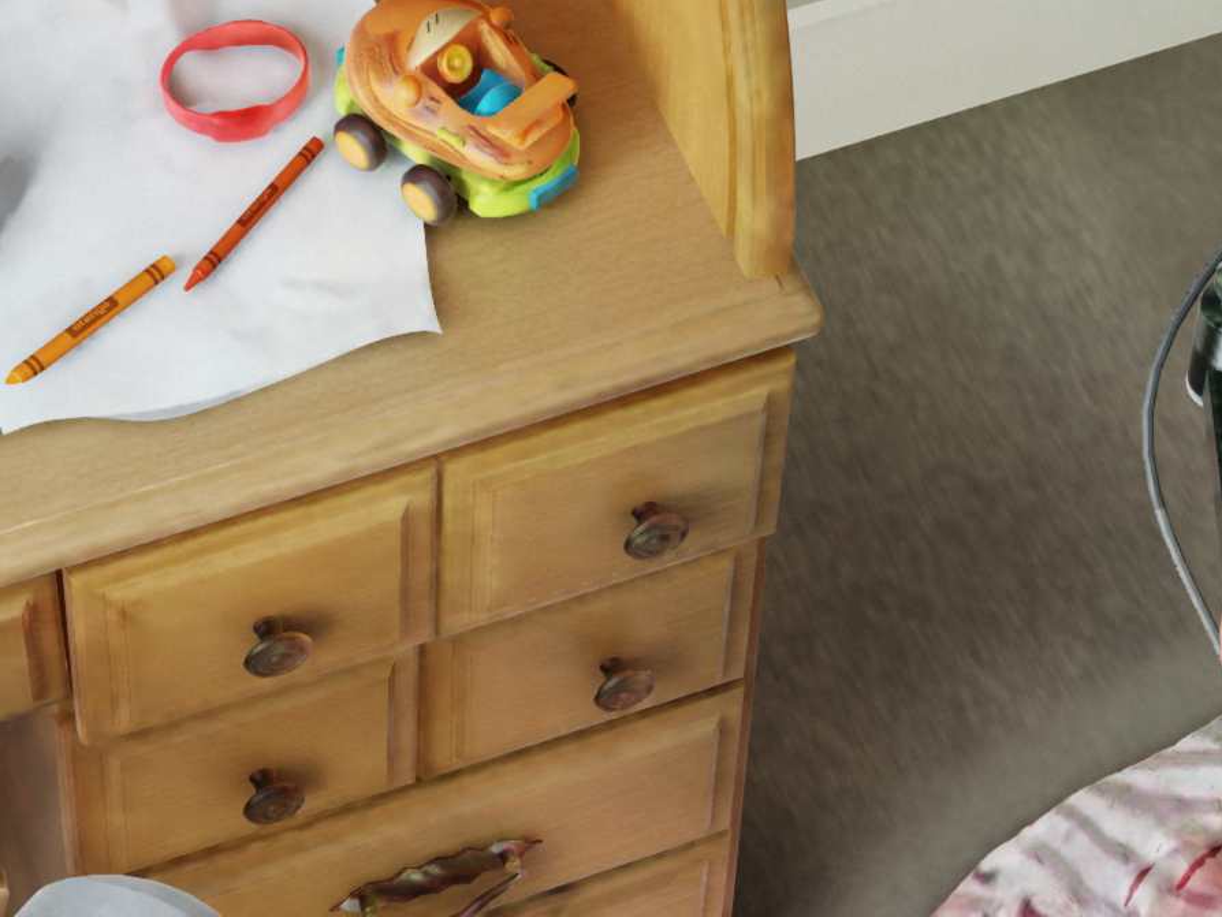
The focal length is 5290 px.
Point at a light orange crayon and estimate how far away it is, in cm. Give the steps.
Position in the image: (36, 362)
Endpoints: (8, 385), (172, 261)
Size in the image = sqrt((172 - 8)**2 + (385 - 261)**2) = 206 px
Actual size ~ 9.7 cm
Distance from the camera = focal length * actual size / size in the image = 5290 * 9.7 / 206 = 249.1 cm
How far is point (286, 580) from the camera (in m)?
2.400
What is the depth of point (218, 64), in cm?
246.1
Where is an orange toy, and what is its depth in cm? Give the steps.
Position in the image: (405, 93)
Endpoints: (336, 106), (573, 106)
Size in the image = 573 - 336 = 237 px
Actual size ~ 11.3 cm
Distance from the camera = focal length * actual size / size in the image = 5290 * 11.3 / 237 = 252.2 cm
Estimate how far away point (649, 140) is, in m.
2.452
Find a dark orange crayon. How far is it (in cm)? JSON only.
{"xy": [211, 257], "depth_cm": 239.0}
